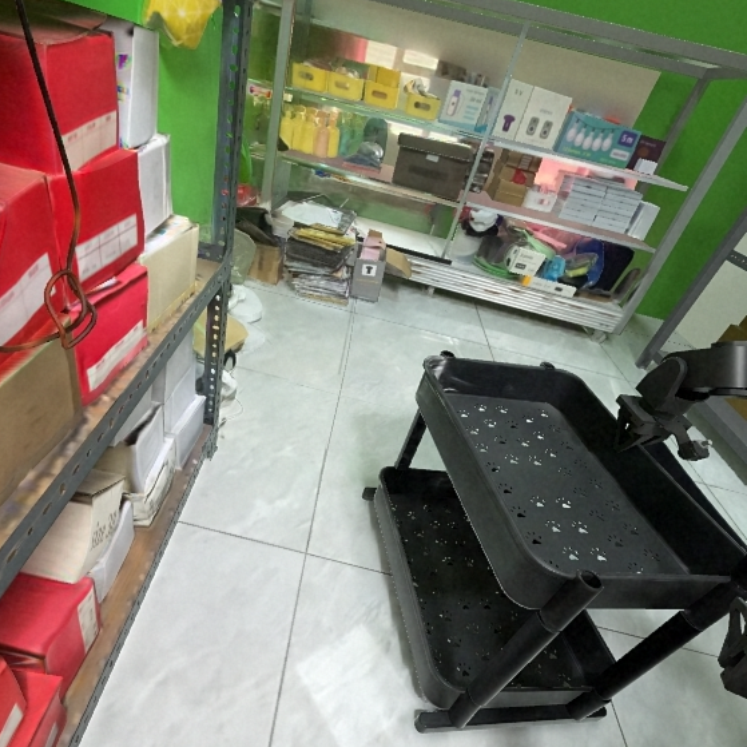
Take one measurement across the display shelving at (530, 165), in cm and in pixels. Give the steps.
True size ≈ 184.4 cm
Opposite edges: (271, 104), (698, 205)
Size in pixels = √((698 - 271)² + (205 - 104)²) = 439 px
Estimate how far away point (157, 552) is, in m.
0.820
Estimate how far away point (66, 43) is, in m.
0.355
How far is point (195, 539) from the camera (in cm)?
95.0
